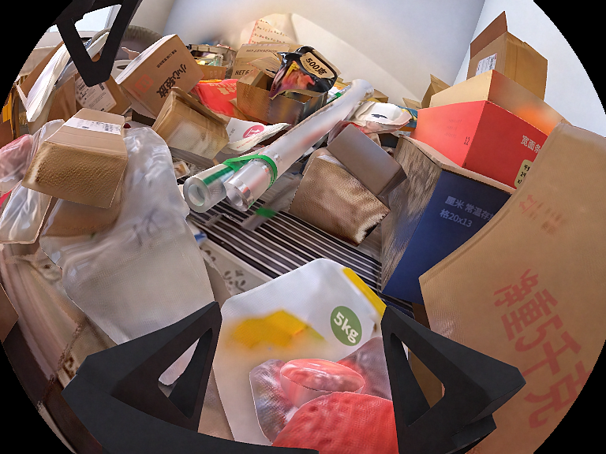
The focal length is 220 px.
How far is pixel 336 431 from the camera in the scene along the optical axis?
95mm

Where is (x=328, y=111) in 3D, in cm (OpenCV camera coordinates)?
(6.5, -29.4, 51.3)

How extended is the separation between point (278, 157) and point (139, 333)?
13.69 inches

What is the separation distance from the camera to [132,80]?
0.355 meters

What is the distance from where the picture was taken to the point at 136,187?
0.220m

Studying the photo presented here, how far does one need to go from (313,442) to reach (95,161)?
0.307m

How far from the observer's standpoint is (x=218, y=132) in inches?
17.61

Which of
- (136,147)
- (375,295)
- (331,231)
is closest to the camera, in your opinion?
(136,147)

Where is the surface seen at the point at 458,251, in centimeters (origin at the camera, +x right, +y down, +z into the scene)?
(17.5, 2.7, 20.9)

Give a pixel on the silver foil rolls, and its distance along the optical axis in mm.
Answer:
(242, 180), 341 mm

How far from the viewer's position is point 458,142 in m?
0.276

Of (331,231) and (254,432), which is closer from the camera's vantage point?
(254,432)

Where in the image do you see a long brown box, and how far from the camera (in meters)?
[84, 144], 0.150 meters

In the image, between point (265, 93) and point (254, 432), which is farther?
point (265, 93)

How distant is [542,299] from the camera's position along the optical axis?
0.283 feet

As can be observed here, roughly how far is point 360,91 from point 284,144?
0.453 m

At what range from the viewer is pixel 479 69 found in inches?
14.76

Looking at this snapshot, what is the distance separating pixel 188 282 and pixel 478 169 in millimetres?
406

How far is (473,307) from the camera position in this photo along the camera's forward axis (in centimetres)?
14.5
